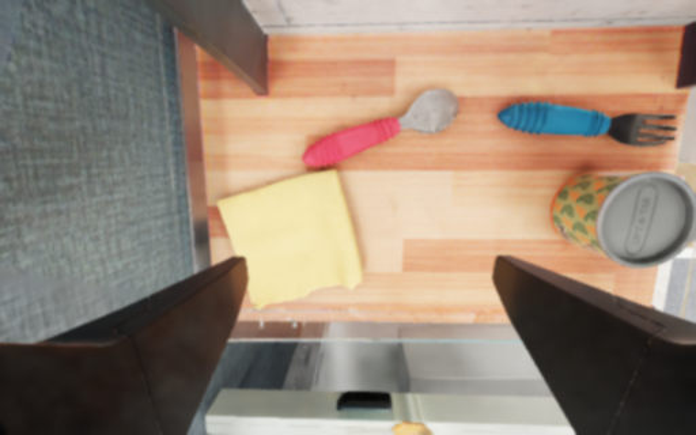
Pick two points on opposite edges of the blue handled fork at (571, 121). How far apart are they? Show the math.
Physical size ≈ 12.7 cm
Edges: (497, 114), (652, 130)
Apparent size = √((652 − 497)² + (130 − 114)²) = 156 px
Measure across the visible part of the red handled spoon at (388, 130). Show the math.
Physical size ≈ 13.1 cm
Edges: (308, 165), (458, 100)
Apparent size = √((458 − 308)² + (165 − 100)²) = 163 px
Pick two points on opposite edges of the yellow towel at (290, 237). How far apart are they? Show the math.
Physical size ≈ 10.2 cm
Edges: (275, 182), (307, 294)
Apparent size = √((307 − 275)² + (294 − 182)²) = 116 px
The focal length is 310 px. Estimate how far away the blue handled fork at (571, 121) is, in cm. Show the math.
Distance from the camera = focal length × physical size / apparent size = 310 × 12.7 / 156 = 25.2 cm
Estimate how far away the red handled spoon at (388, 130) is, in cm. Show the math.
Distance from the camera = focal length × physical size / apparent size = 310 × 13.1 / 163 = 24.9 cm
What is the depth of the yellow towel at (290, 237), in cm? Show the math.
Distance from the camera = focal length × physical size / apparent size = 310 × 10.2 / 116 = 27.3 cm
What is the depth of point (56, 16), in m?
0.170
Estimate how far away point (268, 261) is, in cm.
27.5
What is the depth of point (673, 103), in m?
0.249
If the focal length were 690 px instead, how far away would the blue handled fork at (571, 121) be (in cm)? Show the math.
Distance from the camera = focal length × physical size / apparent size = 690 × 12.7 / 156 = 56.2 cm
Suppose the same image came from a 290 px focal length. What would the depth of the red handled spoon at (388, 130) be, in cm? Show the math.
Distance from the camera = focal length × physical size / apparent size = 290 × 13.1 / 163 = 23.3 cm
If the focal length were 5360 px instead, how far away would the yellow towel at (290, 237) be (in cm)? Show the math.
Distance from the camera = focal length × physical size / apparent size = 5360 × 10.2 / 116 = 471.3 cm
